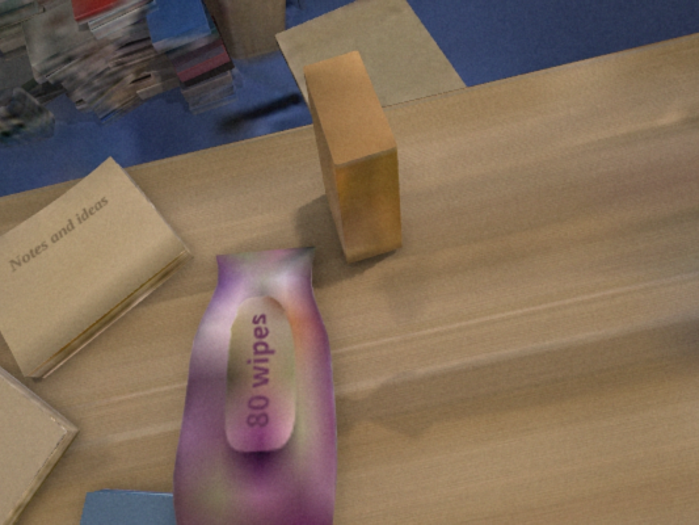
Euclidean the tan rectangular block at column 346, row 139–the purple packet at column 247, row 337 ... 16.8 cm
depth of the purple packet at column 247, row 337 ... 30.5 cm
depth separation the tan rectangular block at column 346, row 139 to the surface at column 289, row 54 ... 63.9 cm
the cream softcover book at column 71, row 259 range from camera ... 38.7 cm
